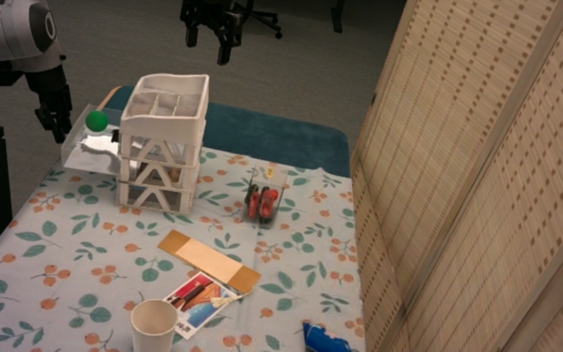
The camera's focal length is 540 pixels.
the spot at column 82, row 207 ↔ the white drawer organizer seen at column 145, row 129 distance ... 23.3 cm
estimated 3D distance, the white paper cup seen at column 152, row 326 to the green ball seen at column 98, row 120 ... 54.8 cm
distance the bookmark seen at column 244, row 279 to the clear box seen at column 256, row 204 ... 18.7 cm
the white paper cup seen at column 152, row 326 observed depth ... 90.7 cm
